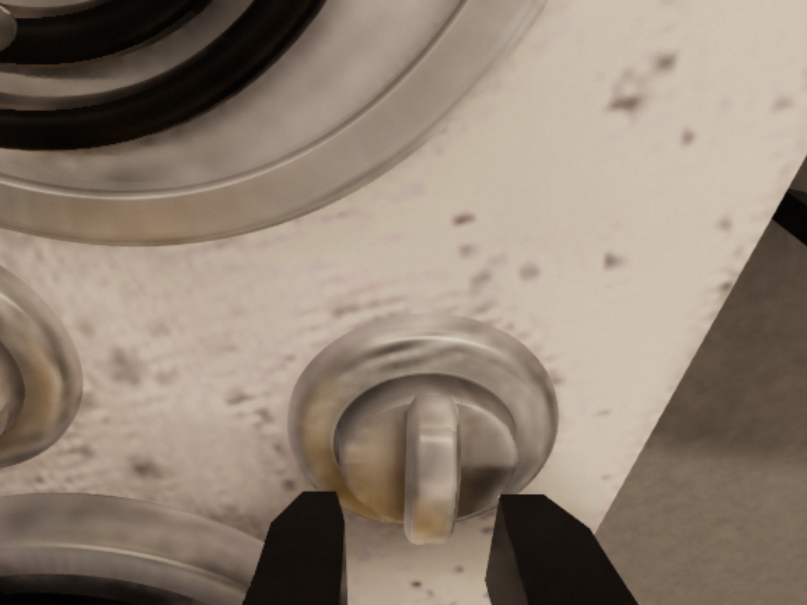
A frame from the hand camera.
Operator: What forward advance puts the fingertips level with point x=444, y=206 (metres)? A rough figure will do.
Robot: 0.02 metres
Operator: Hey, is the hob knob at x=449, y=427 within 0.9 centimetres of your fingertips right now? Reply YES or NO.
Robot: NO
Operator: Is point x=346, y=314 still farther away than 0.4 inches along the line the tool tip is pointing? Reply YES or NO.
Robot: YES
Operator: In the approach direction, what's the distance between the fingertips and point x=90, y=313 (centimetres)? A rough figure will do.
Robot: 2 centimetres
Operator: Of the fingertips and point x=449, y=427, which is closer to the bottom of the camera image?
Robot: The fingertips
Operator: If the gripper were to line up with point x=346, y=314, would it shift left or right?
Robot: Left
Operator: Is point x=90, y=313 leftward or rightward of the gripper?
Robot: Left
